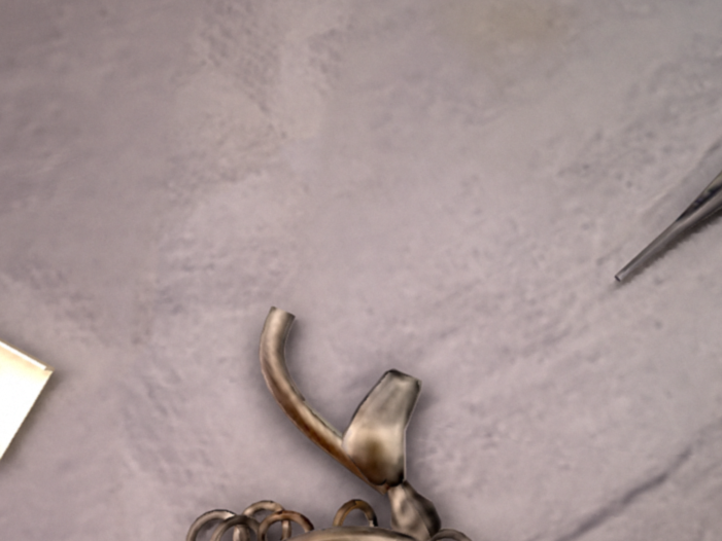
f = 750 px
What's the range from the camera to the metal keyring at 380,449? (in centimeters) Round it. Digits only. 10
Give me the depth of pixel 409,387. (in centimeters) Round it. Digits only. 10
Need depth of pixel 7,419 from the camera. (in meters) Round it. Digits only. 0.10
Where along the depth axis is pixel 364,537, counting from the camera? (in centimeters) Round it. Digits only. 9
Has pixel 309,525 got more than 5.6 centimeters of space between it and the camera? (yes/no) Yes.
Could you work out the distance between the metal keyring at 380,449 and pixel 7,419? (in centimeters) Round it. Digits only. 5
